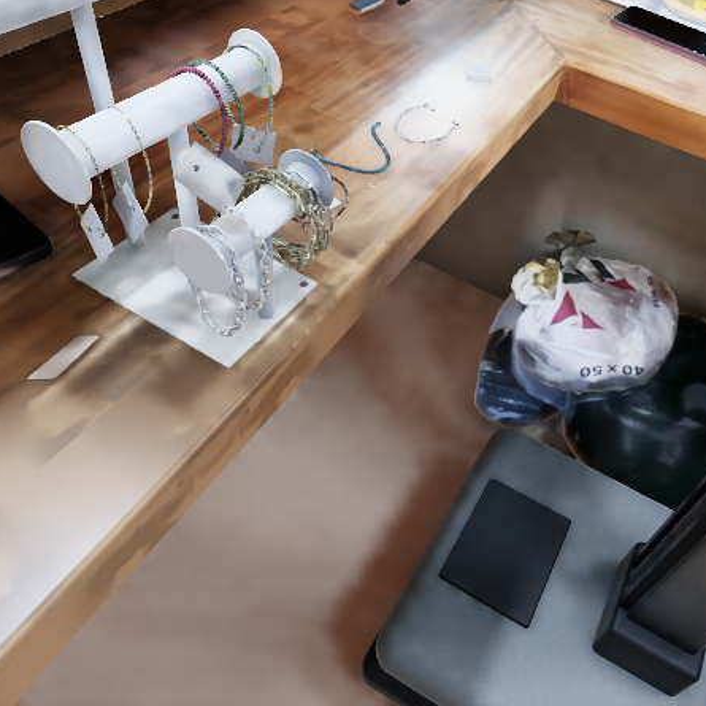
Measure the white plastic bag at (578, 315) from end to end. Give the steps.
Real size ≈ 32.4 cm
Edges: (514, 276), (660, 366)
Apparent size = √((660 - 514)² + (366 - 276)²) = 172 px
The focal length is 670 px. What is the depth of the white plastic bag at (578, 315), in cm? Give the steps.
Distance from the camera = focal length · real size / apparent size = 670 · 32.4 / 172 = 126.2 cm
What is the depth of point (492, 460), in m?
1.168
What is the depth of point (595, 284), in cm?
127.1
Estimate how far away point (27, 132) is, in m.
0.324
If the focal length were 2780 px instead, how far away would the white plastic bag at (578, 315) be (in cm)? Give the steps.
Distance from the camera = focal length · real size / apparent size = 2780 · 32.4 / 172 = 523.7 cm
